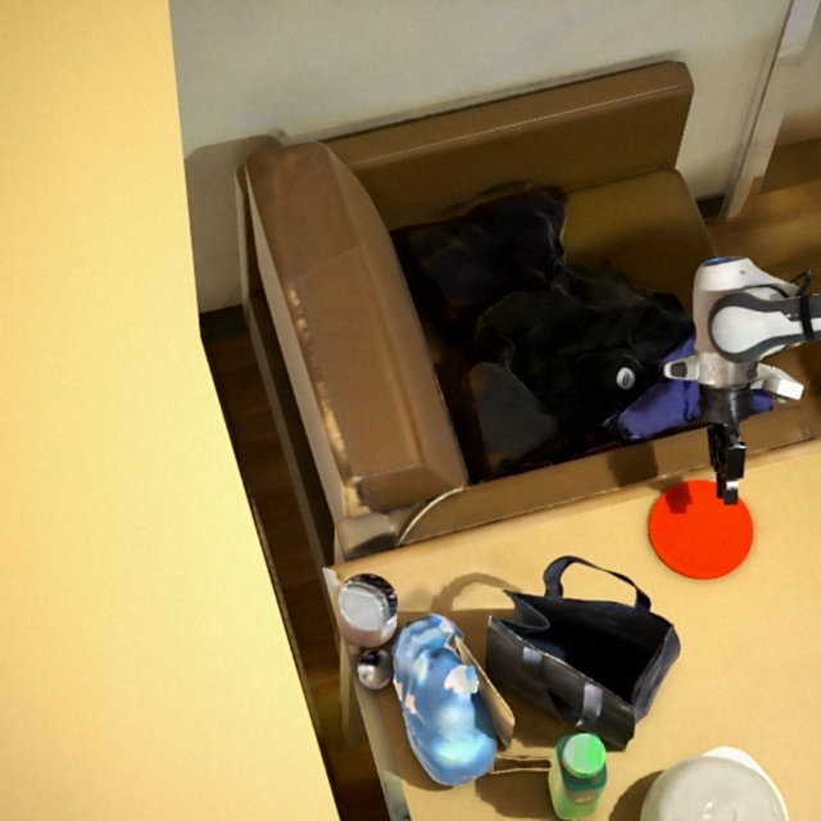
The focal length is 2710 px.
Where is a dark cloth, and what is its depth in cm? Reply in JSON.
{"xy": [448, 264], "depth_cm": 449.0}
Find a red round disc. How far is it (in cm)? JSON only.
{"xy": [679, 533], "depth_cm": 406.7}
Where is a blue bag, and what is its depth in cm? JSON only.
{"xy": [459, 743], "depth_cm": 380.1}
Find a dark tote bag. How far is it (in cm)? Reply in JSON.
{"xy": [618, 679], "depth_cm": 397.8}
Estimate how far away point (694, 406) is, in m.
4.358
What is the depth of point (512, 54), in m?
4.369
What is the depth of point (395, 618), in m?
3.950
